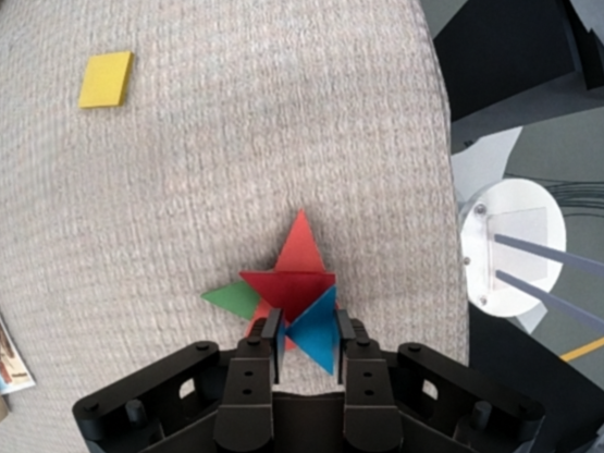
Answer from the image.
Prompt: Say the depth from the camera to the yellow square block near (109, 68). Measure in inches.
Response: 6.4 in

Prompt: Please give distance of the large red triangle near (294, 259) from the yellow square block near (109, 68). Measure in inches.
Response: 6.7 in

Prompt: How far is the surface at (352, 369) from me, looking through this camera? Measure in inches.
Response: 3.3 in

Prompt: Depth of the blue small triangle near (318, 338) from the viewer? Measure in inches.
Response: 6.0 in

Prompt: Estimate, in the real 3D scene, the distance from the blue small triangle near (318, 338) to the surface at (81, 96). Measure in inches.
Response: 8.3 in

